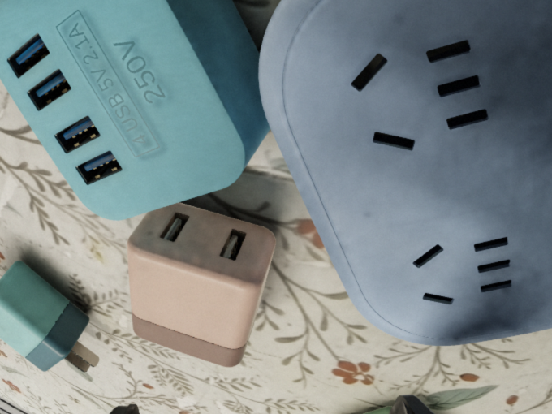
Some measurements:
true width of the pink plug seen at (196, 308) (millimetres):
39
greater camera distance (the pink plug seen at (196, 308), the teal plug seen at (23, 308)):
teal plug
